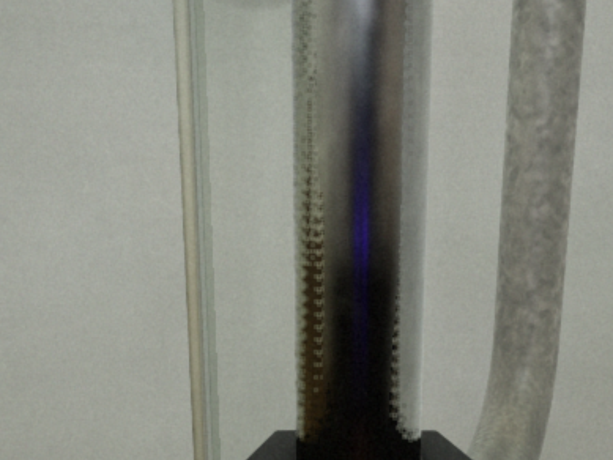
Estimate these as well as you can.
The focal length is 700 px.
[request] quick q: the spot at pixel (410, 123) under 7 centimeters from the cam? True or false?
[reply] False
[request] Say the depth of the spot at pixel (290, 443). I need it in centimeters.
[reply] About 10.9 centimeters.
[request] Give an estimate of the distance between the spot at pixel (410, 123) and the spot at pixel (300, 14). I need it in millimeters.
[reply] The distance is about 19 millimeters.
